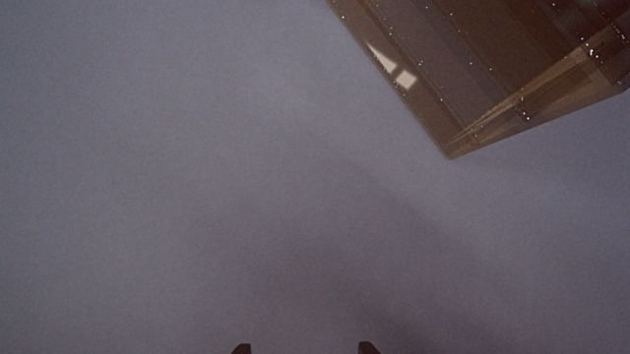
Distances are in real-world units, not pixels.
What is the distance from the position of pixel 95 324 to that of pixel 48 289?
0.081ft

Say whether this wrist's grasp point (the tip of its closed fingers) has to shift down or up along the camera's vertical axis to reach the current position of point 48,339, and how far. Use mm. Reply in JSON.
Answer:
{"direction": "down", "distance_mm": 20}

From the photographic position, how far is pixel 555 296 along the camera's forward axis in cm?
19.3

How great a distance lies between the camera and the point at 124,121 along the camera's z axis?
19.4 cm

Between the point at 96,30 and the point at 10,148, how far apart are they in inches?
2.57

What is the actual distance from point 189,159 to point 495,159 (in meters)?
0.141

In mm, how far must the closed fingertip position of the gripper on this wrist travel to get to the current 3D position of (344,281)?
80

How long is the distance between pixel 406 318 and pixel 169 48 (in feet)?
0.532

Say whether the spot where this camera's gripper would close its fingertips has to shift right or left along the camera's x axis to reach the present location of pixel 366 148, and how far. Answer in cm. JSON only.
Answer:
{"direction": "right", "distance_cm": 2.6}

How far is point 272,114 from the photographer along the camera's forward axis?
0.652ft

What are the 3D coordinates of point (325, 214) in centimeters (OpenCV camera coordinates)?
(0.5, 1.7, 19.3)

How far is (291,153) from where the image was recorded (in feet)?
0.644

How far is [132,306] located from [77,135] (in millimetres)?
79

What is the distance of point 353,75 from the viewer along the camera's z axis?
0.204 m

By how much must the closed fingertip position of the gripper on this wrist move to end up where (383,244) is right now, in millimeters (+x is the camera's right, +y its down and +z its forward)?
(33, -17, 82)

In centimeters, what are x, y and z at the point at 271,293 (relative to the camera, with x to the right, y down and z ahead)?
(-1.9, 5.0, 18.6)

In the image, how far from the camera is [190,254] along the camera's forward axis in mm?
187

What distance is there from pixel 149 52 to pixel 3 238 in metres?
0.102

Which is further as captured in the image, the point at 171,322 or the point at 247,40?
the point at 247,40

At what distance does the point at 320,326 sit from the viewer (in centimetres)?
18.6

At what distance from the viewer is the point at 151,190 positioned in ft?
0.624

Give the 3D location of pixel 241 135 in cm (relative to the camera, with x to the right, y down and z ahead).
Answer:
(-3.3, -1.9, 19.6)

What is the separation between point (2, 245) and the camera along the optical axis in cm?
18.3

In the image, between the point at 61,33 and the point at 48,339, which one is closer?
the point at 48,339
